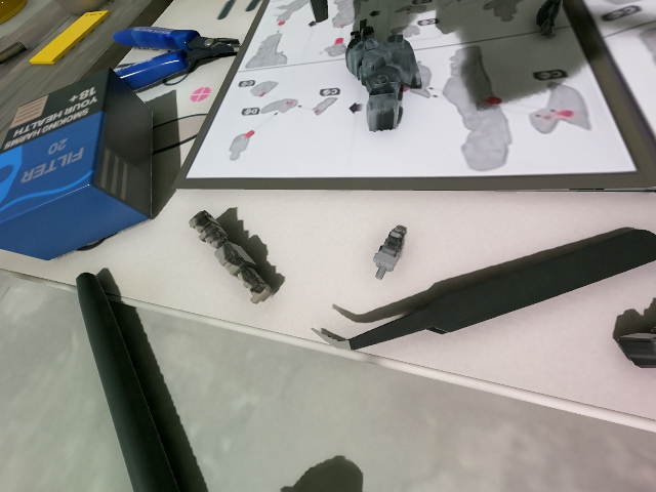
### At what distance from the camera does the black tweezers at (467, 300) appear?
A: 32mm
B: 17mm
C: 62mm
D: 118mm
C

### Is the yellow flat bar at (67, 36) more distant from the camera than 100mm?
A: No
B: Yes
B

### Is the small blue box at (68, 205) set back farther from the camera than the spot at (10, 27)?
A: Yes
B: No
B

### Is the black hobby knife at (113, 366) more distant from the camera than 50mm?
A: Yes
B: No
A

### Estimate depth: the blue side nippers at (133, 75).
A: 148mm
B: 84mm
C: 27mm
D: 47mm
A

### How far from the camera would you say the gray joint at (382, 260) is?
A: 136mm
B: 72mm
B

### How much distance lies between the yellow flat bar at (67, 36) and the blue side nippers at (133, 75), point to point?
A: 120mm
B: 187mm
C: 77mm
D: 49mm
B

